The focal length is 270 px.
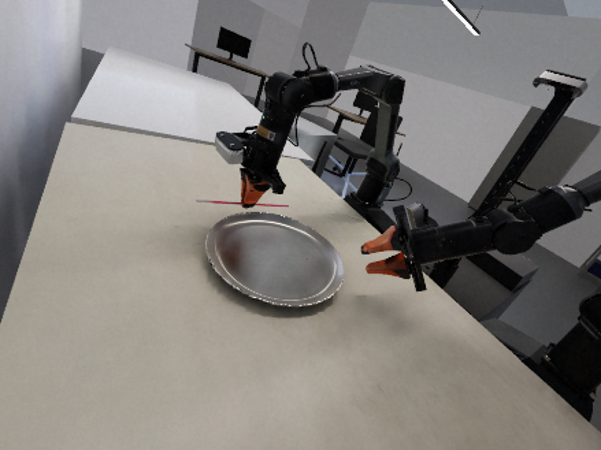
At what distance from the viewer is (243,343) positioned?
369mm

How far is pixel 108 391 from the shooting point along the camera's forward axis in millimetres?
293

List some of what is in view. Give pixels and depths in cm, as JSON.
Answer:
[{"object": "round metal plate", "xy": [290, 268], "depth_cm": 51.3}]

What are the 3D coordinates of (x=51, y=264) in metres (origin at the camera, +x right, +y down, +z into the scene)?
(-0.307, 0.043, 0.381)

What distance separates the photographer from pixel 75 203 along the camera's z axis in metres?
0.48

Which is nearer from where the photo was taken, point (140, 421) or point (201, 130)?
point (140, 421)

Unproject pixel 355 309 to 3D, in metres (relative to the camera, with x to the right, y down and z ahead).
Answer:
(0.100, 0.140, 0.479)

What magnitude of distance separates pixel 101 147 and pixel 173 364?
575 mm

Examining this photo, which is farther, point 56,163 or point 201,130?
point 201,130

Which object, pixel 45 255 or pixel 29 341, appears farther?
pixel 45 255

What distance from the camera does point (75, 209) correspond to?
18.58 inches

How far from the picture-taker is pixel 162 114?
97.7cm

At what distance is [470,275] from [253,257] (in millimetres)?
809

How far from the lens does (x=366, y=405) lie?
351 mm

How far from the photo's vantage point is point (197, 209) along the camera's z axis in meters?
0.58

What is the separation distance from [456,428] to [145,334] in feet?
1.31

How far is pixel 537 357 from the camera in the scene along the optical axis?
1.635 ft

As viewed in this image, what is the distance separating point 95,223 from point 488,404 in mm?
656
